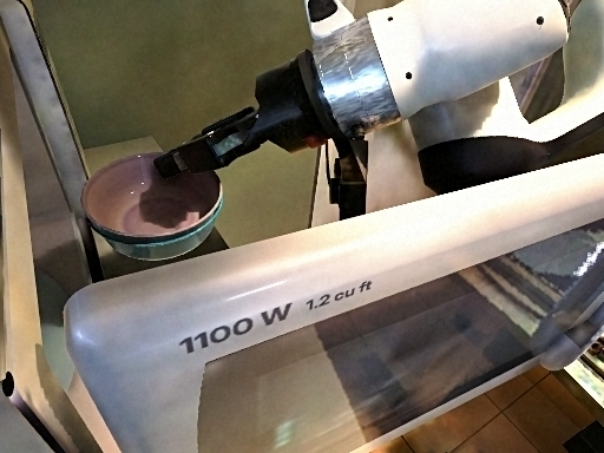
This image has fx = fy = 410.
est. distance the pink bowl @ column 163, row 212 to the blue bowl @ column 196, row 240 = 6.1 cm
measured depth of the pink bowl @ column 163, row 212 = 38.7 cm
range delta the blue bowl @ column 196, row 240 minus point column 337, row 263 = 18.5 cm
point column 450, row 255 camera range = 19.5 cm
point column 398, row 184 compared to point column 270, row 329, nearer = point column 270, row 329
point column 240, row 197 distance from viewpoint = 100.7 cm
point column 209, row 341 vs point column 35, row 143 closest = point column 209, row 341
